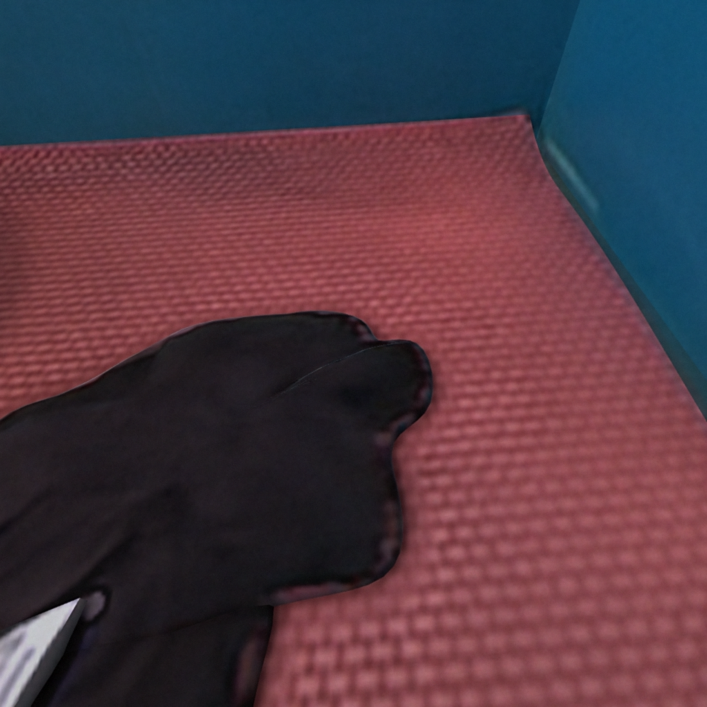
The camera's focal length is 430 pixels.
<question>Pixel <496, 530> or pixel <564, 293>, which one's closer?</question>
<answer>pixel <496, 530></answer>
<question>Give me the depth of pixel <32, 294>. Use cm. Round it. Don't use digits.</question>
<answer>twenty-seven centimetres</answer>
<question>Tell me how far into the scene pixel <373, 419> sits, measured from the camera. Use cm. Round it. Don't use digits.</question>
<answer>nineteen centimetres</answer>
